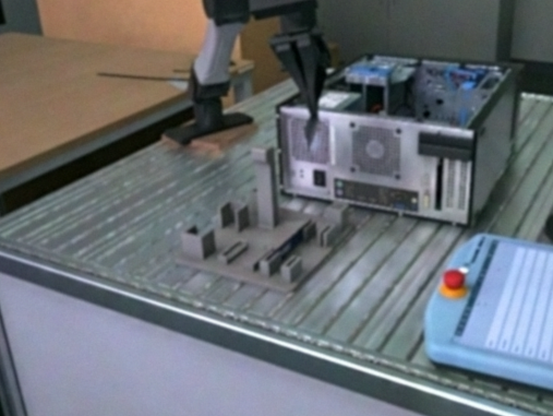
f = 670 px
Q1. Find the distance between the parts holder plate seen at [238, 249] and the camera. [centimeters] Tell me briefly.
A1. Close to 106.1 cm.

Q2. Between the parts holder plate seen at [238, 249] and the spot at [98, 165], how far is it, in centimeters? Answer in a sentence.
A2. I get 130.3 cm.

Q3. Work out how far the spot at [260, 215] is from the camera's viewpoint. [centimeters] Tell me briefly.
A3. Roughly 113.3 cm.

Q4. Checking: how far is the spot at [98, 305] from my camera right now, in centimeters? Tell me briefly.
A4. Looks like 104.8 cm.

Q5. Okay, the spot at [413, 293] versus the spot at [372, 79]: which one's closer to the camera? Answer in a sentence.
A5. The spot at [413, 293] is nearer.

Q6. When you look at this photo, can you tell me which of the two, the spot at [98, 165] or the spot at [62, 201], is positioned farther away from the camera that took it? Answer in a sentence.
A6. The spot at [98, 165] is the farther one.

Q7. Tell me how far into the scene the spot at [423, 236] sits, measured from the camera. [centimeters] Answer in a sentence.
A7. The camera is 108.9 cm from the spot at [423, 236].

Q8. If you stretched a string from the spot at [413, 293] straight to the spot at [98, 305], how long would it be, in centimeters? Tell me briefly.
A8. Somewhere around 46.5 cm.

